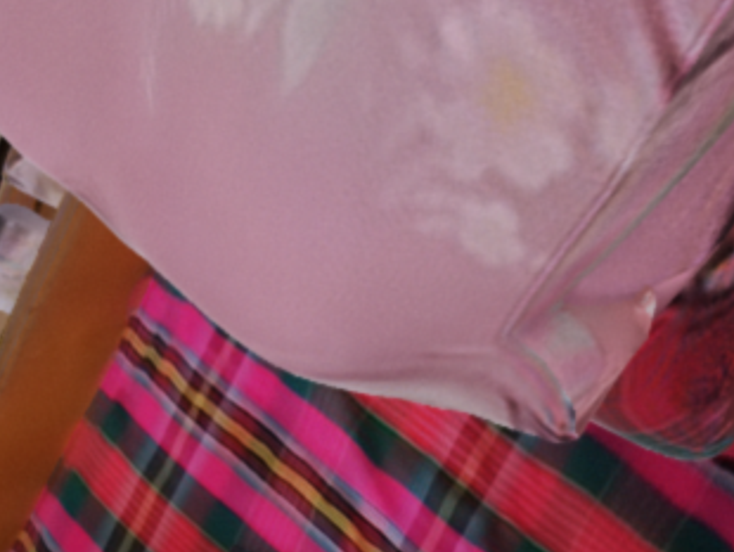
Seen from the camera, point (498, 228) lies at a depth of twenty-seven inches.
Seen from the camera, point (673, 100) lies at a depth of twenty-five inches.
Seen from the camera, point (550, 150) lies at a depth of twenty-six inches.
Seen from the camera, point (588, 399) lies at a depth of twenty-nine inches.
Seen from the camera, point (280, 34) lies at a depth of twenty-six inches.
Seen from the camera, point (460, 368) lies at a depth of twenty-nine inches.
